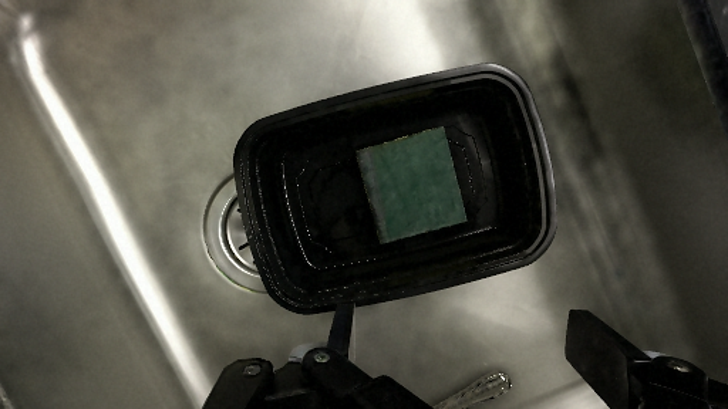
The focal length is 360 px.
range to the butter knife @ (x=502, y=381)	319 mm
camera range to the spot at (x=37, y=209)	265 mm
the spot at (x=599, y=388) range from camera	125 mm
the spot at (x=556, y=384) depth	329 mm
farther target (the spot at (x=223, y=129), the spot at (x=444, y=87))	the spot at (x=223, y=129)
